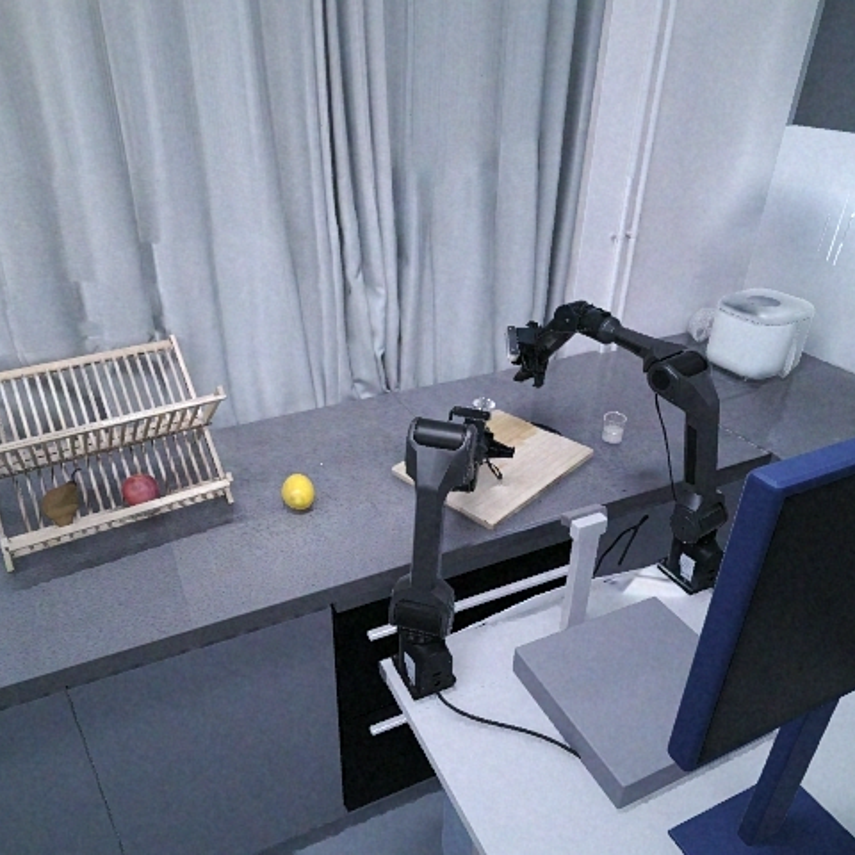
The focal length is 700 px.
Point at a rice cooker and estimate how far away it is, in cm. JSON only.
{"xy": [749, 325], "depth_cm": 183.9}
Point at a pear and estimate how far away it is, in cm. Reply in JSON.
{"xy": [52, 506], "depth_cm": 127.8}
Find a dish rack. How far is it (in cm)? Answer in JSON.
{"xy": [65, 451], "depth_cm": 133.6}
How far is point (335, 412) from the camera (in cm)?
176.7
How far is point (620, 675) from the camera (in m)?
1.102
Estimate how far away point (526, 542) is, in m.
1.381
